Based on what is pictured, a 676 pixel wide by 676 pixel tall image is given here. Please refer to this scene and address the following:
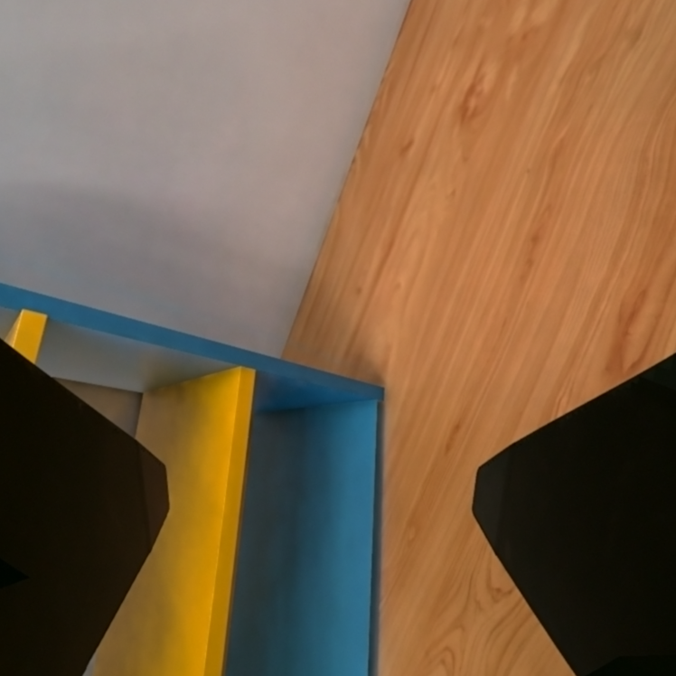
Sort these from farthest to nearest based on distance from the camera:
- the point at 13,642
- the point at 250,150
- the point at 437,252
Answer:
the point at 250,150, the point at 437,252, the point at 13,642

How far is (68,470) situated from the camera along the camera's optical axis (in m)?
0.059

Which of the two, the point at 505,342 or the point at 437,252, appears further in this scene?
the point at 437,252

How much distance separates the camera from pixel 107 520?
70 millimetres

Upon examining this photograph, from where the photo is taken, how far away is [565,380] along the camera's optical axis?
293mm

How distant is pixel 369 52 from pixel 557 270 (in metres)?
0.347

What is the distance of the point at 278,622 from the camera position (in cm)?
41.3

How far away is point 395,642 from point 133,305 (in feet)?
1.199

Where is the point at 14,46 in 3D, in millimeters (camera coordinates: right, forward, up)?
(-246, 330, 221)

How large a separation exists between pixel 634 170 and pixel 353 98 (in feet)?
1.036

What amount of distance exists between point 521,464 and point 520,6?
0.448 metres

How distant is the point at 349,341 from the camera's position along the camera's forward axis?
456 millimetres

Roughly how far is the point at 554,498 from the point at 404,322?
0.335 m

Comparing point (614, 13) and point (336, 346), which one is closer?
point (614, 13)

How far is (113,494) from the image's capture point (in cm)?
7.2

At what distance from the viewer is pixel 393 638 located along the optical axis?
13.24 inches

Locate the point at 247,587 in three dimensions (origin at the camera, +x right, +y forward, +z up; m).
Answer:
(-0.096, 0.460, -0.261)

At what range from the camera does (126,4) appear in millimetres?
365

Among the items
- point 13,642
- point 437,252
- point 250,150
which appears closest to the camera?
point 13,642

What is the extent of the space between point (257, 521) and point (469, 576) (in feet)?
0.808

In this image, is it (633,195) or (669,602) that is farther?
(633,195)

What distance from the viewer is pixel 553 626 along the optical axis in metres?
0.073

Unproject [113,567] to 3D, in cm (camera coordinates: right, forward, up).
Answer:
(-3.7, 7.2, -3.8)
